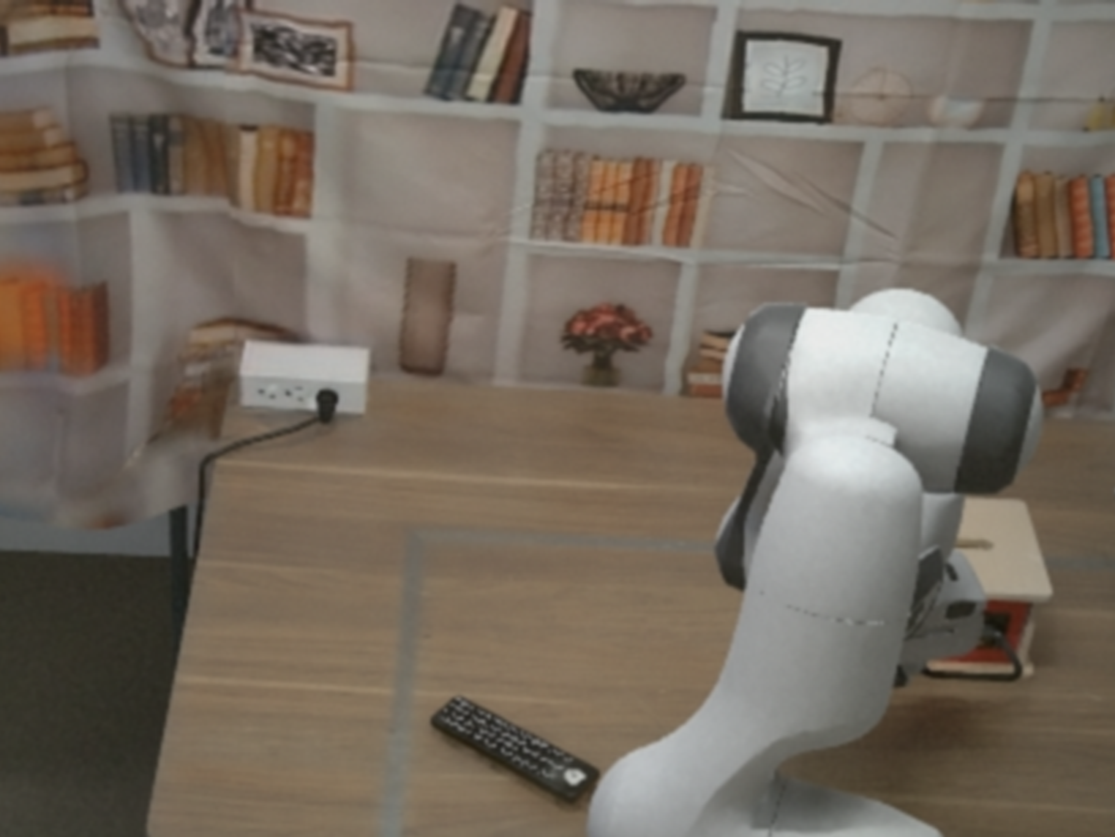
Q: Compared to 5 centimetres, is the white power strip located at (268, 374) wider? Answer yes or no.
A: yes
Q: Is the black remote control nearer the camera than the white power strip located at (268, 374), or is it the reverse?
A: black remote control
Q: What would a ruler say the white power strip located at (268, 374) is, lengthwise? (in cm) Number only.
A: 14
